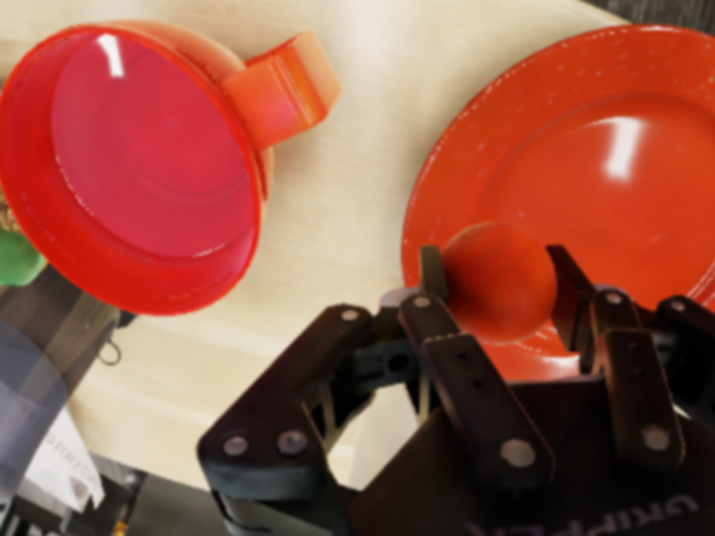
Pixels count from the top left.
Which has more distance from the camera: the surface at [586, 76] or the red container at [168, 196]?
red container at [168, 196]
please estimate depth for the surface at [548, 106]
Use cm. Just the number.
19.8
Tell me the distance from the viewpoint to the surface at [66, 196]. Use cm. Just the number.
22.6
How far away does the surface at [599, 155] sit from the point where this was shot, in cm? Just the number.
22.3
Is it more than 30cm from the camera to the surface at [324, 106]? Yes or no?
no
